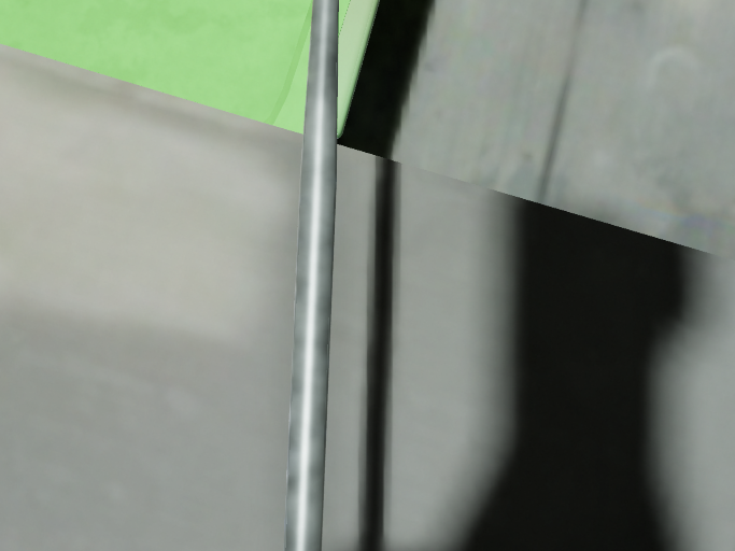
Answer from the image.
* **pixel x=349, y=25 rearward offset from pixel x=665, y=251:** 125 millimetres
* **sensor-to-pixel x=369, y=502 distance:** 142 millimetres
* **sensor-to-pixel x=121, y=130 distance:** 153 millimetres
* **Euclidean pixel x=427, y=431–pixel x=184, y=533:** 43 millimetres
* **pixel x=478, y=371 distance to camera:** 142 millimetres
